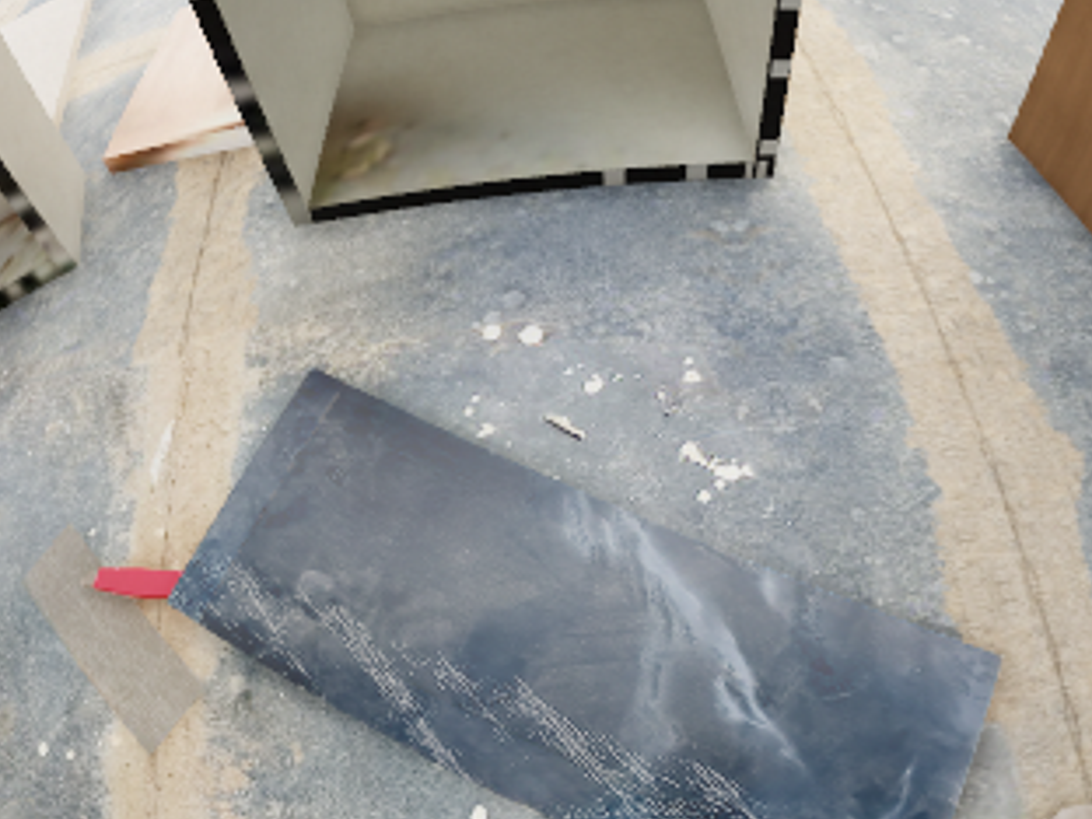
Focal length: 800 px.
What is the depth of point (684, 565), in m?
0.512
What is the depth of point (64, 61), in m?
0.791
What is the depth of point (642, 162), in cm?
63.8
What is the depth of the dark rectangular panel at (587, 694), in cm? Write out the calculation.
Real span ≈ 19.8 cm
Edge pixels: (538, 815), (658, 525)
Span in pixels = sqrt((658 - 538)^2 + (815 - 525)^2) = 314 px
Distance = focal length * real span / span in pixels = 800 * 19.8 / 314 = 50.4 cm
